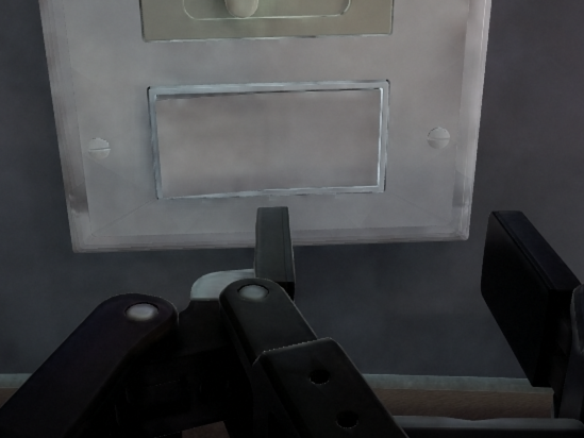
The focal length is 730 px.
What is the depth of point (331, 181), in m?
0.21
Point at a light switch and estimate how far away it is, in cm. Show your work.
Position in the image: (198, 138)
Endpoints: (158, 146), (378, 139)
Size in the image = √((378 - 158)² + (146 - 139)²) = 220 px
True size ≈ 6.2 cm
Distance = focal length · true size / size in the image = 730 · 6.2 / 220 = 20.6 cm
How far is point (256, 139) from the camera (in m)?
0.21
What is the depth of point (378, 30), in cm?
19.6
